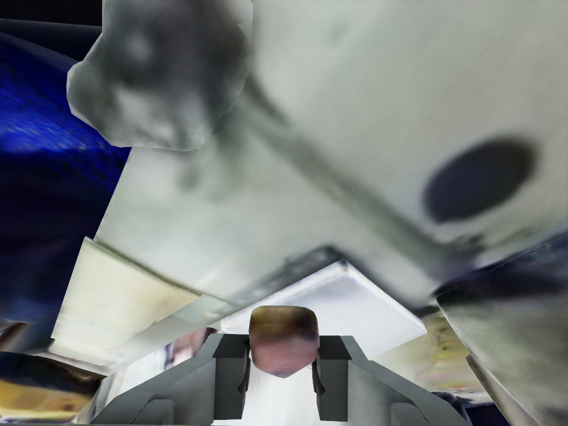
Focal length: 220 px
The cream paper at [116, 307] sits 4.9 inches from the camera.
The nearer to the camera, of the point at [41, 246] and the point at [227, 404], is the point at [227, 404].
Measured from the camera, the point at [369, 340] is 5.3 inches away.
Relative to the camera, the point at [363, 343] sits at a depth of 5.4 inches.
